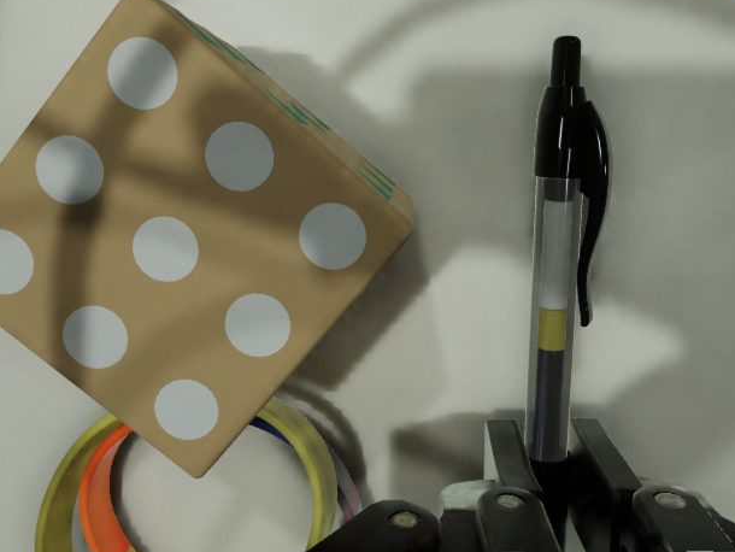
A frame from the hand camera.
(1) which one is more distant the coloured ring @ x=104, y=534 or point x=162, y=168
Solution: coloured ring @ x=104, y=534
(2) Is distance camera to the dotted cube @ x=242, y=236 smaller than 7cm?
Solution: No.
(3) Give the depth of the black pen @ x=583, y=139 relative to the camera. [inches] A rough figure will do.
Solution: 5
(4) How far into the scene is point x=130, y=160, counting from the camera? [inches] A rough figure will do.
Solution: 4
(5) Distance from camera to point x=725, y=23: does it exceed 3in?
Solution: Yes.
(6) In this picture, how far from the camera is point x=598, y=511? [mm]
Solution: 134
